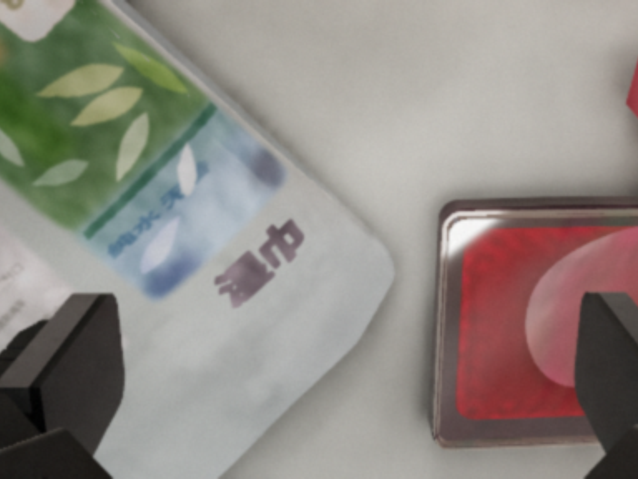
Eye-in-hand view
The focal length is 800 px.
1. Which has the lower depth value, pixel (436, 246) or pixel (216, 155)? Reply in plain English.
Closer: pixel (216, 155)
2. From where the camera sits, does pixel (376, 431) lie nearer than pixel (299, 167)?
no
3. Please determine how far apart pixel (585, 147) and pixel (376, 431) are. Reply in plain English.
That's roughly 11.7 cm.
